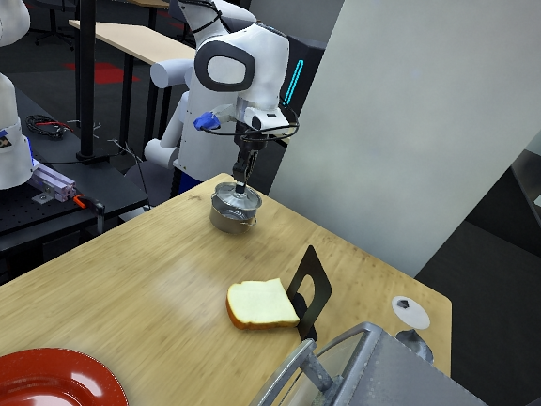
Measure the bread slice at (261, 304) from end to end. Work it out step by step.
True size ≈ 13.3 cm
Opposite edges: (226, 307), (290, 302)
Size in pixels = √((290 - 226)² + (307 - 302)²) = 64 px
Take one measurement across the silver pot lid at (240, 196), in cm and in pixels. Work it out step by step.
True size ≈ 12.0 cm
Opposite edges: (215, 188), (261, 204)
Size in pixels = √((261 - 215)² + (204 - 188)²) = 49 px
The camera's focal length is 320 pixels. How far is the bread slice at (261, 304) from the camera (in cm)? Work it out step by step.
Depth = focal length × true size / size in pixels = 320 × 13.3 / 64 = 66.5 cm
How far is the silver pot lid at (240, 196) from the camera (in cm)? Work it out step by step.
Depth = focal length × true size / size in pixels = 320 × 12.0 / 49 = 78.4 cm
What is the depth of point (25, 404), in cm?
42.2
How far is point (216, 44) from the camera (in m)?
0.564
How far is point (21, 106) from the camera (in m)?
1.161
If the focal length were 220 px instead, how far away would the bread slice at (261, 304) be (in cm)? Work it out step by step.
Depth = focal length × true size / size in pixels = 220 × 13.3 / 64 = 45.7 cm
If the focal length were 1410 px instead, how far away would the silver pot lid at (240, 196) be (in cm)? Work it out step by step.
Depth = focal length × true size / size in pixels = 1410 × 12.0 / 49 = 345.3 cm
